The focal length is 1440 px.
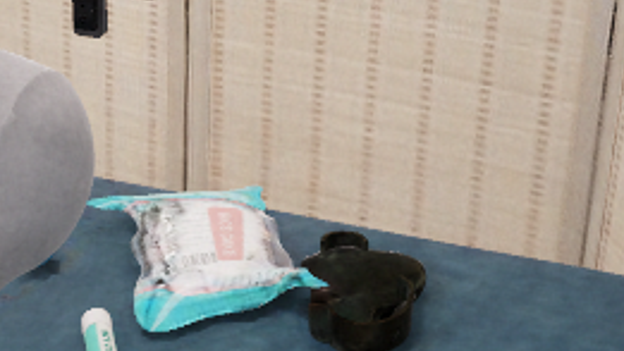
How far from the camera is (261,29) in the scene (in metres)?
1.65

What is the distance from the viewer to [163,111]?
1746mm

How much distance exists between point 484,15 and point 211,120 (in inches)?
14.41

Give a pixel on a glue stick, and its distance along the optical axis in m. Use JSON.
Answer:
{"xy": [104, 337], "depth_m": 1.148}

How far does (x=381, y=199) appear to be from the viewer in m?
1.67

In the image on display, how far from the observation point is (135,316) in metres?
1.23

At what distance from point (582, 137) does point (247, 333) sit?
1.673 feet

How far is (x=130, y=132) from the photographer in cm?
178.4

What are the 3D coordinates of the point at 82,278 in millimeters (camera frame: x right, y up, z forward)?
(-205, -92, 1282)

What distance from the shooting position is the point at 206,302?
1.22 m

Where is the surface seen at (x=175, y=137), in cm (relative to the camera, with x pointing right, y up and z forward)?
(-16.6, 4.6, 174.7)

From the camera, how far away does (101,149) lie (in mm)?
1817

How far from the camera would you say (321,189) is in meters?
1.70
